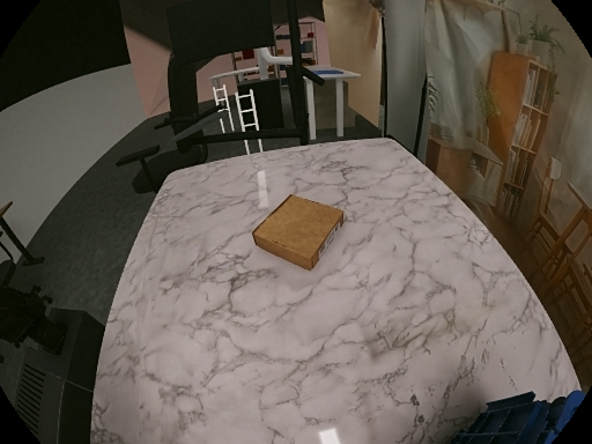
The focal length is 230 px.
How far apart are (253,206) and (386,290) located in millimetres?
291

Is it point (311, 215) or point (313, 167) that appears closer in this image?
point (311, 215)

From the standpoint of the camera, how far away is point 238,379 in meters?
0.218

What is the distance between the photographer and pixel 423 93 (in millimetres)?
956

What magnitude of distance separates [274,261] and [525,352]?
40.7 centimetres

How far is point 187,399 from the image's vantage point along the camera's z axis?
0.196 m

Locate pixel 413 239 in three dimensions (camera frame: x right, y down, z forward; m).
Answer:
(0.194, 0.030, 0.351)

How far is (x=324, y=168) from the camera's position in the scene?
54.1cm

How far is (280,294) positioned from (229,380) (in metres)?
0.134

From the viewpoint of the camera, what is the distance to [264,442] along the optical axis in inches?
6.38

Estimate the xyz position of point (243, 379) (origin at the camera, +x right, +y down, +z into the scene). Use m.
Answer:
(-0.060, 0.179, 0.218)

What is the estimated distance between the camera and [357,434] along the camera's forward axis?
0.161 metres

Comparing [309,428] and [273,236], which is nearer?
[309,428]

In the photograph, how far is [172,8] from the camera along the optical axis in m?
0.487

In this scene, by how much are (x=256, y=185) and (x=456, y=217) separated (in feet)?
1.399

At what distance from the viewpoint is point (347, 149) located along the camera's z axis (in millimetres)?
610

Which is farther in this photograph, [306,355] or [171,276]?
[171,276]
